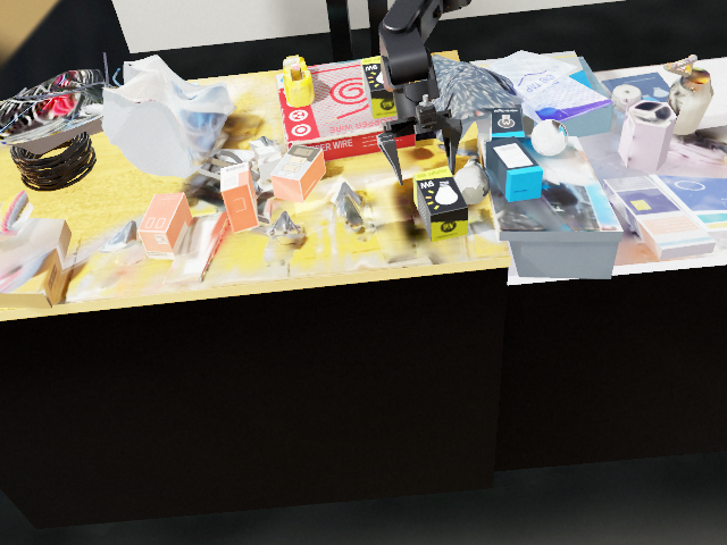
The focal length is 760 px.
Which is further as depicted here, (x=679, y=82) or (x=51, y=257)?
(x=679, y=82)

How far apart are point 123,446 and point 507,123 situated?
94.6 centimetres

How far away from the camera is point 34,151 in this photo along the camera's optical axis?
128.8 cm

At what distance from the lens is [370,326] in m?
1.260

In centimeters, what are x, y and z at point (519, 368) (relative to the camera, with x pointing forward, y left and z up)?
(143.3, -29.4, -18.1)

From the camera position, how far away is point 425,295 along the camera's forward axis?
47.71 inches

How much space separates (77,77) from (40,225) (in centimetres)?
29.0

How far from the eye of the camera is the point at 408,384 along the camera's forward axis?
1.383 m

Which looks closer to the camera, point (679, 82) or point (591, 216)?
point (591, 216)

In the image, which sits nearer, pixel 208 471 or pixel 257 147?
pixel 257 147

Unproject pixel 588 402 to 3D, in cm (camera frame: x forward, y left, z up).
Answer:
(152.7, -45.3, -26.1)

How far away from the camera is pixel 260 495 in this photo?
1652 mm

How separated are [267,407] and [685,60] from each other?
0.965 m

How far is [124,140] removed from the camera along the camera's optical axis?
1.240m

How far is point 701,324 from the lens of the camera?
4.475ft

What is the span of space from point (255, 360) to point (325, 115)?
0.446 m

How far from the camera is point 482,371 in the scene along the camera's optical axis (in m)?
1.367

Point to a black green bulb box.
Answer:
[429, 198]
